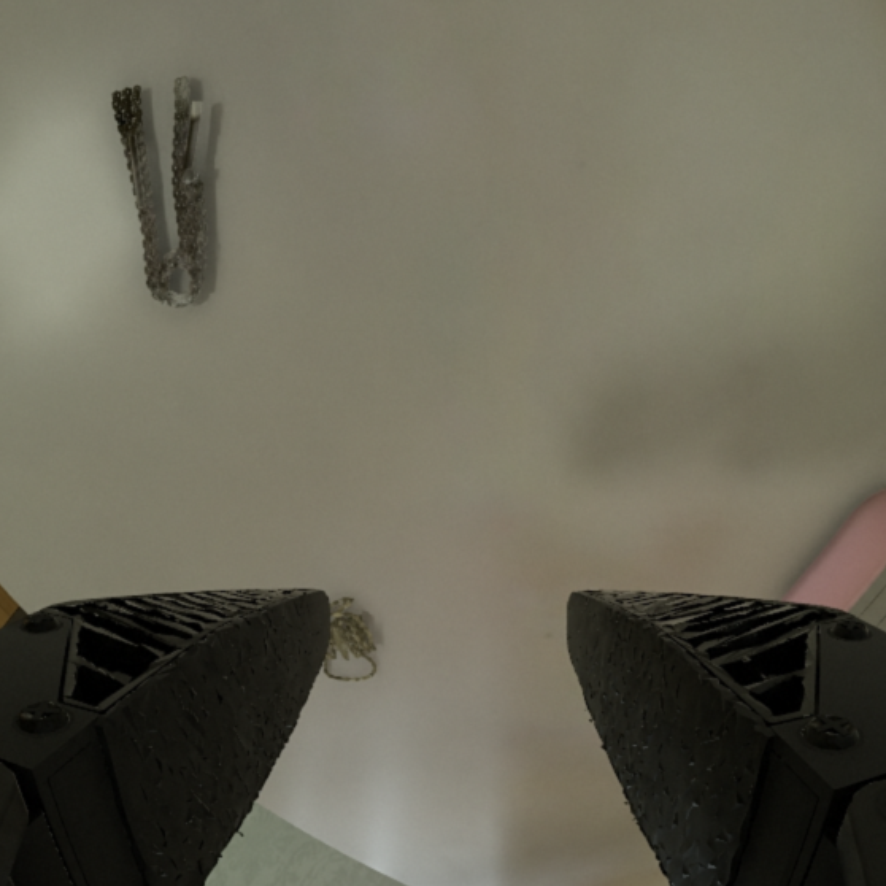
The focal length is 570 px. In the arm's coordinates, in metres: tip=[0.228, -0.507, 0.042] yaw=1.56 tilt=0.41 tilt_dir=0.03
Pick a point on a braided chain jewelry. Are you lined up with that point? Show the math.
Braided chain jewelry: pixel (159, 277)
Going straight down, the gripper lands at: (449, 457)
Error right in the picture: about -0.082 m
Error up in the picture: about 0.057 m
Picture right, in the arm's axes = (cos(yaw), sin(yaw)) = (cos(1.56), sin(1.56)) = (0.011, 1.000)
Picture up, in the arm's axes = (-sin(yaw), cos(yaw)) = (-1.000, 0.011)
Move = error right * picture right + error up * picture up = -0.082 * (0.011, 1.000) + 0.057 * (-1.000, 0.011) = (-0.058, -0.081) m
Target = tip + move = (0.228, -0.507) + (-0.058, -0.081) = (0.170, -0.588) m
Distance to move = sqrt((-0.058)^2 + (-0.081)^2) = 0.100 m
Lined up (within 0.02 m)? 0.100 >= 0.02, so no
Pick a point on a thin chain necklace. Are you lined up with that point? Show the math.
Thin chain necklace: pixel (358, 639)
Going straight down, the gripper lands at: (449, 457)
Error right in the picture: about -0.033 m
Error up in the picture: about -0.070 m
Picture right, in the arm's axes = (cos(yaw), sin(yaw)) = (cos(1.56), sin(1.56)) = (0.011, 1.000)
Picture up, in the arm's axes = (-sin(yaw), cos(yaw)) = (-1.000, 0.011)
Move = error right * picture right + error up * picture up = -0.033 * (0.011, 1.000) + (-0.070) * (-1.000, 0.011) = (0.070, -0.034) m
Target = tip + move = (0.228, -0.507) + (0.070, -0.034) = (0.298, -0.541) m
Distance to move = sqrt(0.070^2 + (-0.034)^2) = 0.078 m
Lined up (within 0.02 m)? 0.078 >= 0.02, so no
